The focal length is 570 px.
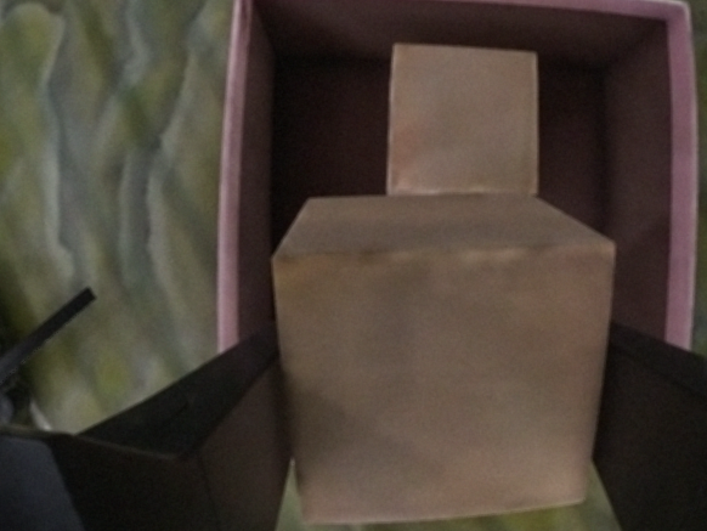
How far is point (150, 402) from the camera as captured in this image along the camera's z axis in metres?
0.066

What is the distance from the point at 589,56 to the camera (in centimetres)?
20.5

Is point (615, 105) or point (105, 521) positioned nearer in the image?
point (105, 521)

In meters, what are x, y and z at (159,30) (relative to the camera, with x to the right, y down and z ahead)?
(-0.089, -0.103, 0.229)

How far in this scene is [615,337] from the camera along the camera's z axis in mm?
84

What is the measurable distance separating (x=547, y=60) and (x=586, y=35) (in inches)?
1.18

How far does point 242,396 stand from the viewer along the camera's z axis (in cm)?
7.0

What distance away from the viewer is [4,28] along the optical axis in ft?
0.761

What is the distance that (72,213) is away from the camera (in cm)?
23.5

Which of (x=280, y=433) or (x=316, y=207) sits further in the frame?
(x=316, y=207)

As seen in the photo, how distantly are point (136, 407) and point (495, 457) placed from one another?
5.4cm

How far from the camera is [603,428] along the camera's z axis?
8.4 cm

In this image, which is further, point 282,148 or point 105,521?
point 282,148

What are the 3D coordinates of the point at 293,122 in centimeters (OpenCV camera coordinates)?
(-2.5, -5.8, 22.5)

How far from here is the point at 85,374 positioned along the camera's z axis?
23.9 cm

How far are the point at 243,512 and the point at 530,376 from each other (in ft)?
0.149

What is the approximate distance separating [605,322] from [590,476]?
19.1 centimetres
